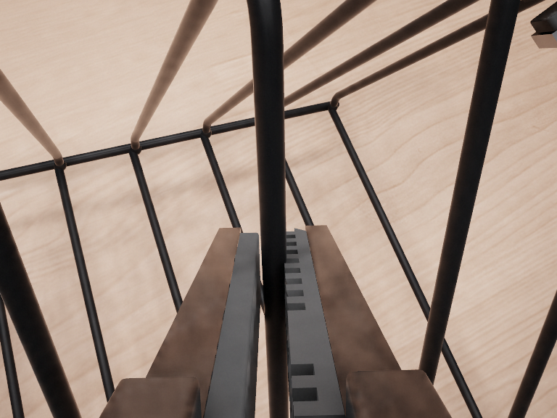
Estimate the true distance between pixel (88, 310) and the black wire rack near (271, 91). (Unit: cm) About 17.4 centimetres
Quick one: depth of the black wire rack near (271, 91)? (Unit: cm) About 6.5 centimetres
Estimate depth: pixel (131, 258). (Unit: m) About 0.256 metres
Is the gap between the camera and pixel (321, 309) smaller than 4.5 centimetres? No
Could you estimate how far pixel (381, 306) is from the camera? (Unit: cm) About 26.7 centimetres
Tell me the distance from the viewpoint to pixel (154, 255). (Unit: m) About 0.259 metres
